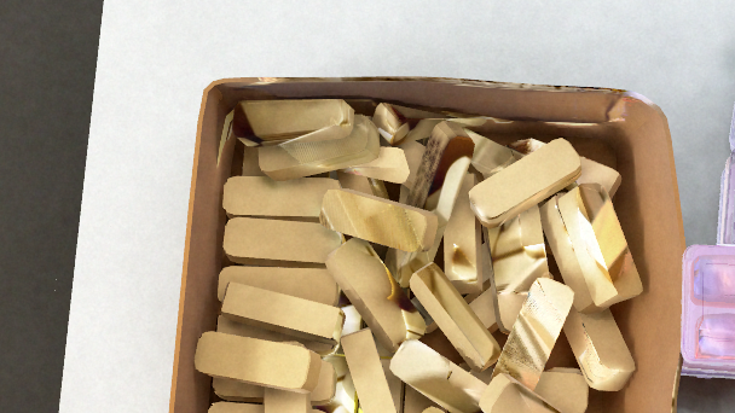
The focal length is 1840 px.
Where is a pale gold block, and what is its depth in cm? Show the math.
Location: (518, 195)
Edge pixels: (473, 213), (576, 153)
Apparent span = sqrt((576 - 473)^2 + (213 - 153)^2) = 119 px
True span: about 11.3 cm
Distance from the camera = focal length * true span / apparent span = 1840 * 11.3 / 119 = 174.7 cm
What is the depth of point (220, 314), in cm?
176.3
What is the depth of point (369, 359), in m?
1.735
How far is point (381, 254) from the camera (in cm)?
180.0
